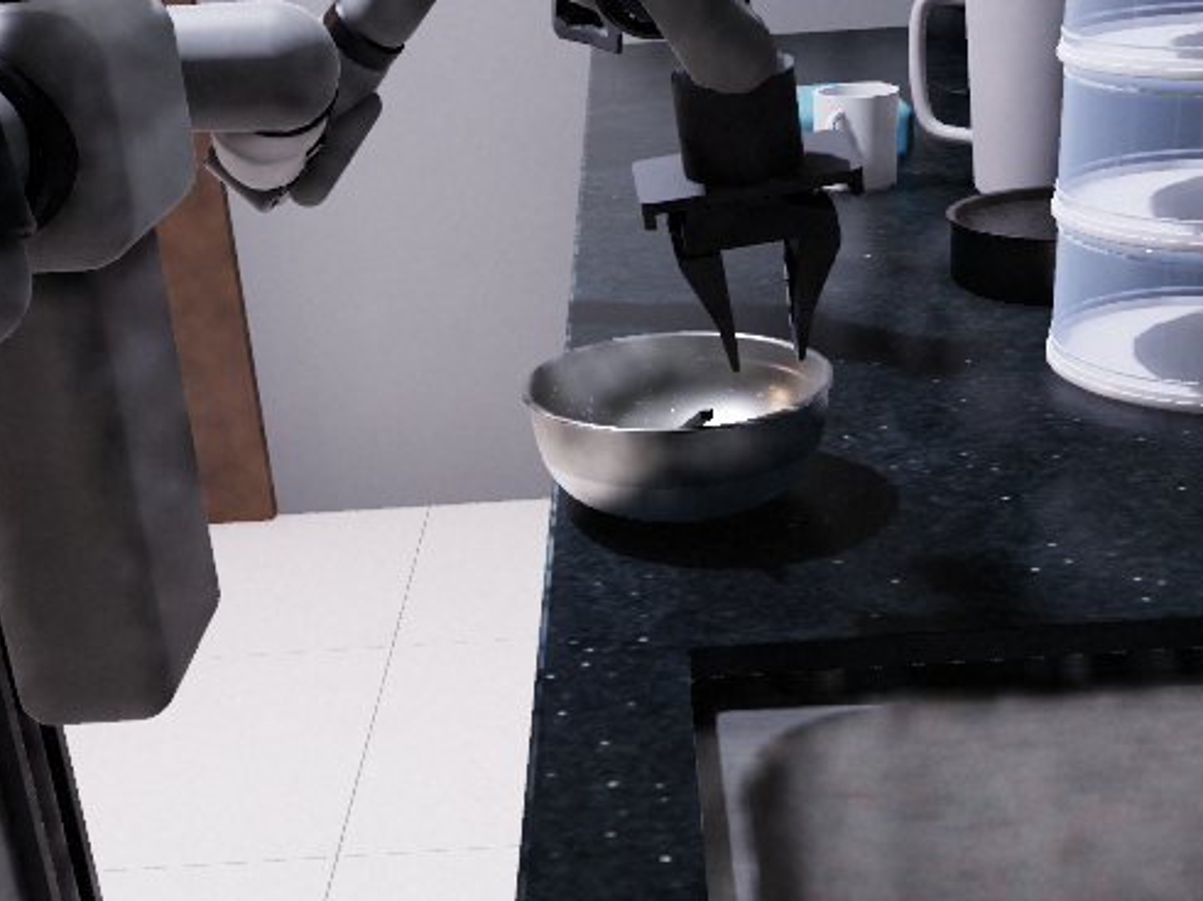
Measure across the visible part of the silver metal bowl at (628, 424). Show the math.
Real size ≈ 16.3 cm
Edge pixels: (534, 426), (822, 426)
Size in pixels = 822 − 534 = 288 px
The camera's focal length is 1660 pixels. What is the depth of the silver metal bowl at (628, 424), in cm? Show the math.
Depth = focal length × real size ÷ size in pixels = 1660 × 16.3 ÷ 288 = 94.0 cm
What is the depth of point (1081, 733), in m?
0.819
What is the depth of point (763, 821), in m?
0.778
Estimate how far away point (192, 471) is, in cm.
107.3
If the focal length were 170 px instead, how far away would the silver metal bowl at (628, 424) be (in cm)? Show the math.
Depth = focal length × real size ÷ size in pixels = 170 × 16.3 ÷ 288 = 9.6 cm
